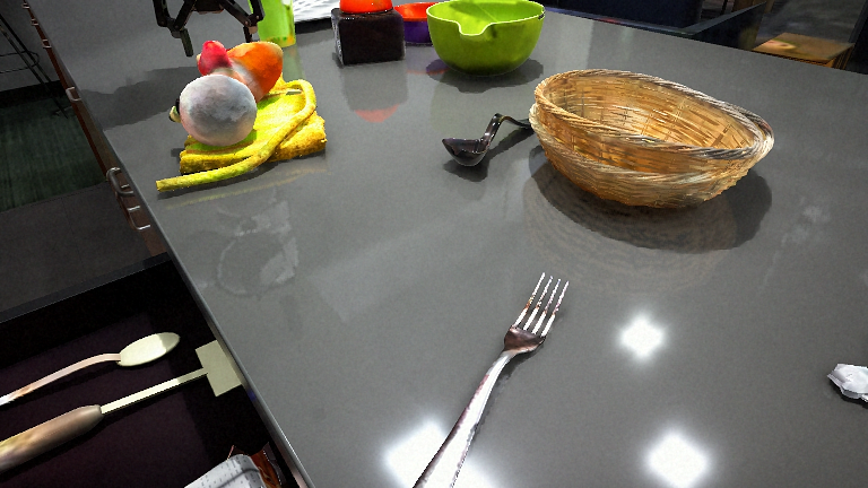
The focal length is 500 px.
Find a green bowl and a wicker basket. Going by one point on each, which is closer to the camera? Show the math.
Green bowl: at (496, 50), depth ≈ 74.9 cm
Wicker basket: at (650, 124), depth ≈ 57.1 cm
Depths: 57.1 < 74.9
Closer to the camera: wicker basket
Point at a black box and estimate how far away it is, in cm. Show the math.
Pixel: (380, 28)
Edge pixels: (333, 34), (403, 28)
Span in pixels = √((403 - 333)² + (34 - 28)²) = 70 px
Real span ≈ 12.1 cm
Depth = focal length × real span / span in pixels = 500 × 12.1 / 70 = 86.4 cm
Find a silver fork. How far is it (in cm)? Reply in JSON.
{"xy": [437, 467], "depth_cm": 27.3}
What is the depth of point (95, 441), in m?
0.430
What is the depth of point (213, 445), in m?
0.424
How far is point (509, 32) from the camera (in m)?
0.733
